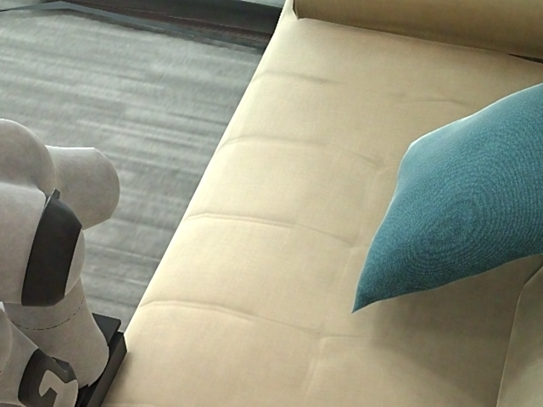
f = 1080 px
### What's the range from the camera to the point at (371, 90)?
2.05 m

### Looking at this photo, what's the depth of the point at (3, 41)?
2.82 m

### How far away from the viewer does the blue cushion at (494, 178) sit?
1.51 m

### The point at (322, 79) and the blue cushion at (494, 178): distance?
0.62 m

### What depth would a depth sensor at the camera report for the point at (456, 372)?
1.61 m

